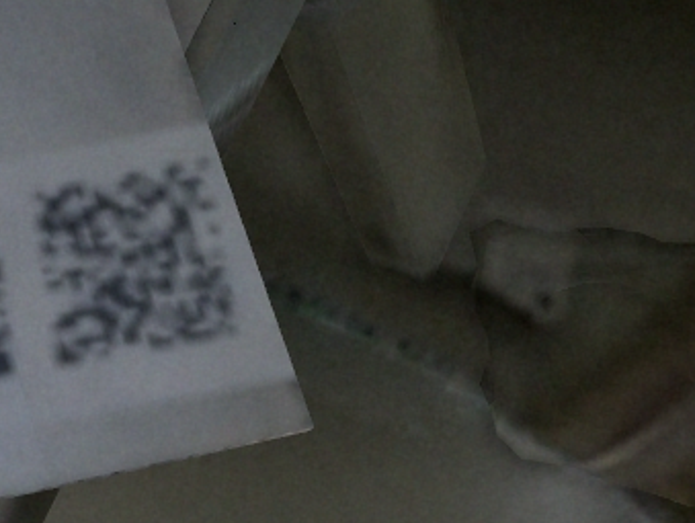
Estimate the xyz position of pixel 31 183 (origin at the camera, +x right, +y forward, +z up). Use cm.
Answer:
(-7.6, 56.9, 1.9)

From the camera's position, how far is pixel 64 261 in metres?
0.564

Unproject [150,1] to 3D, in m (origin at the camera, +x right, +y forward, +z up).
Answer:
(-0.050, 0.607, 0.066)

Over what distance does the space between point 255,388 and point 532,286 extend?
0.424 metres

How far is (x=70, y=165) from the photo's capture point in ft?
1.889

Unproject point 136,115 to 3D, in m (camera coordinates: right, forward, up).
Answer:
(-0.053, 0.590, 0.036)

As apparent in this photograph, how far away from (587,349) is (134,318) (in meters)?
0.427

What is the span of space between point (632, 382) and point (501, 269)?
80mm

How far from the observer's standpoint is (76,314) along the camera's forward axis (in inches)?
22.00

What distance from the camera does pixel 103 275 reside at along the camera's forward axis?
56.6 cm

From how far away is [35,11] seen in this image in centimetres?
59.1

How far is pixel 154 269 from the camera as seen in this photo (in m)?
0.573

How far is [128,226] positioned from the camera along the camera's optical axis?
575 millimetres

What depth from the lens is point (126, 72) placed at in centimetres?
59.4

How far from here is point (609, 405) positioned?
957 mm
